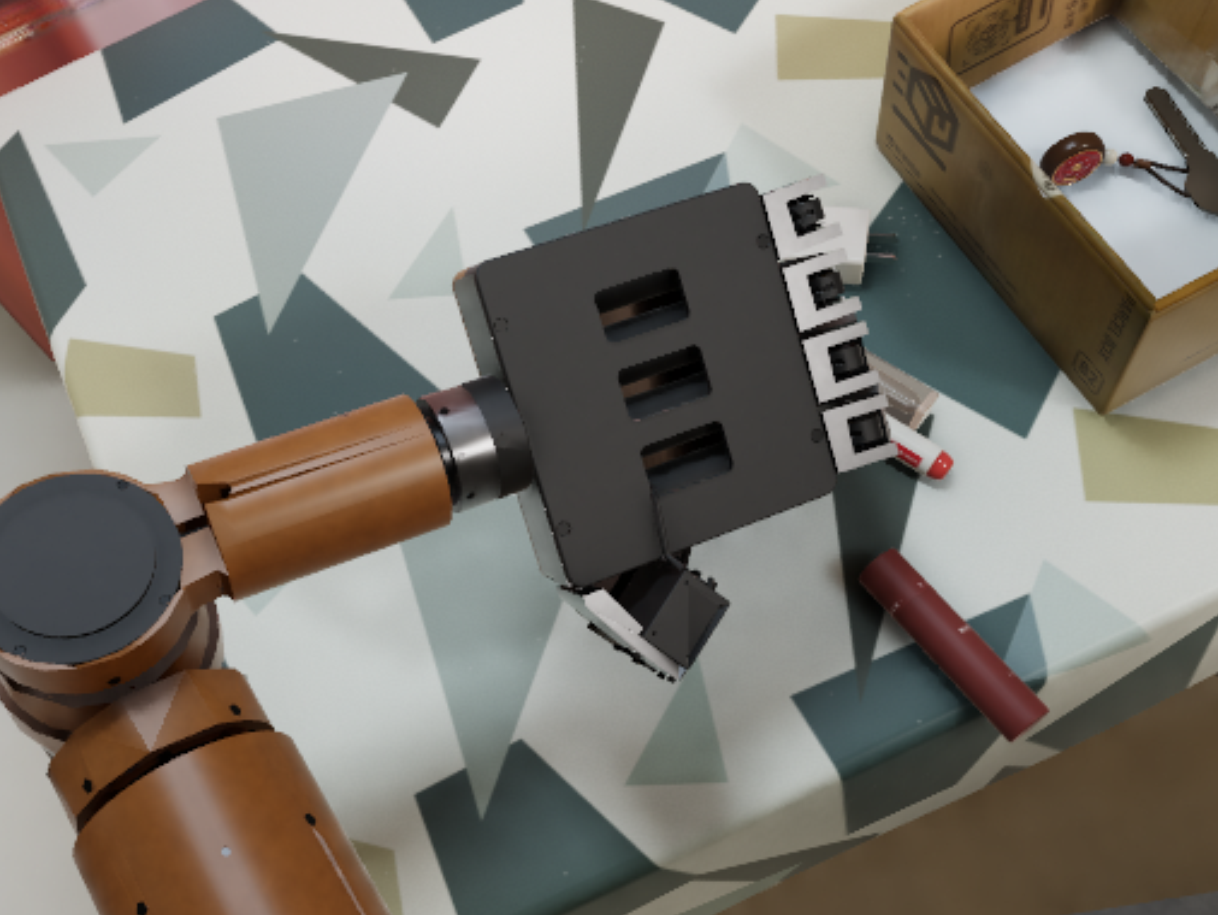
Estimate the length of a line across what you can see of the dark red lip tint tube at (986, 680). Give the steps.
Real size ~ 7.5 cm
Edges: (911, 599), (1031, 729)
Size in pixels = sqrt((1031 - 911)**2 + (729 - 599)**2) = 177 px
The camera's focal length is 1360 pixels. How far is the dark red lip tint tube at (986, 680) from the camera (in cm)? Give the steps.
Distance from the camera = focal length * real size / size in pixels = 1360 * 7.5 / 177 = 57.6 cm
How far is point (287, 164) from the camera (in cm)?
80.4
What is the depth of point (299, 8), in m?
0.85
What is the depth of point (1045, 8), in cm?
69.8
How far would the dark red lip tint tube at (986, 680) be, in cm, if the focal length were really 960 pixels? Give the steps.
Distance from the camera = focal length * real size / size in pixels = 960 * 7.5 / 177 = 40.7 cm
